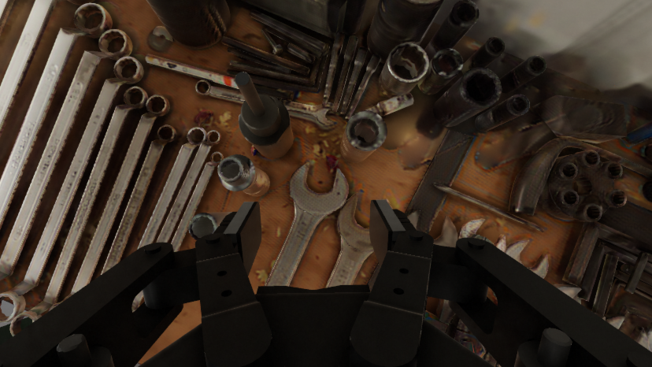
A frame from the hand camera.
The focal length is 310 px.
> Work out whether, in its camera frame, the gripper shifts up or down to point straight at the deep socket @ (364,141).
up
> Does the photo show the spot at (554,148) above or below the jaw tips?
above
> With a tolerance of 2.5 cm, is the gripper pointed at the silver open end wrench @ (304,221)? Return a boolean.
false
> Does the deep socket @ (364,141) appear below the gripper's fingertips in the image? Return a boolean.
false
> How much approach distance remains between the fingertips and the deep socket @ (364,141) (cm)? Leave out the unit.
13.5
